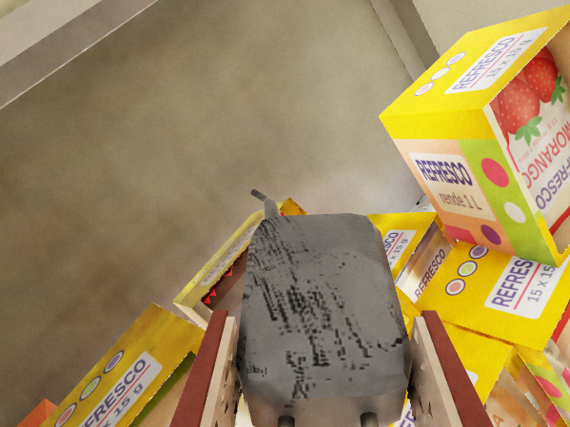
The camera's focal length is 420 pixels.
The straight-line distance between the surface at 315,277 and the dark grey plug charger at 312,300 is 0.8 centimeters.
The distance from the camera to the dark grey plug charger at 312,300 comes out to 10.6 centimeters.
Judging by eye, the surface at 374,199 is 54.4 centimeters from the camera.
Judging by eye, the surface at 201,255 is 43.5 centimeters from the camera.
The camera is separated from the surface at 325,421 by 9.7 centimeters.
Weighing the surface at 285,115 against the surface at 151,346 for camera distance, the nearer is the surface at 151,346.
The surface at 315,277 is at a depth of 11.2 centimeters.
